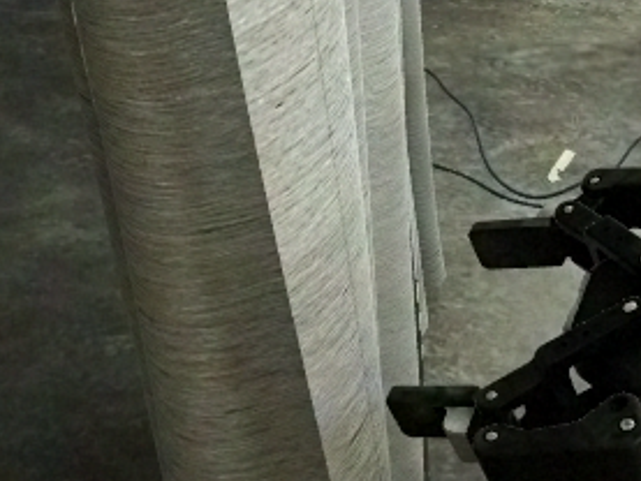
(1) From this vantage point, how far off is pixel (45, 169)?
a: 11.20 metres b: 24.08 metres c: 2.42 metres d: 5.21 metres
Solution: c: 2.42 metres
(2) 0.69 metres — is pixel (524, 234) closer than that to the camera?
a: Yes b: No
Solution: a: Yes
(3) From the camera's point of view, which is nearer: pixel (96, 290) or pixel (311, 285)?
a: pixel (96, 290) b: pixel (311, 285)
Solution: b: pixel (311, 285)
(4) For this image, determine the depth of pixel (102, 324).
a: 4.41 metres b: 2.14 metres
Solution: b: 2.14 metres
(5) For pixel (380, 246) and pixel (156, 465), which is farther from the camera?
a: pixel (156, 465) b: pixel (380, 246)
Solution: a: pixel (156, 465)
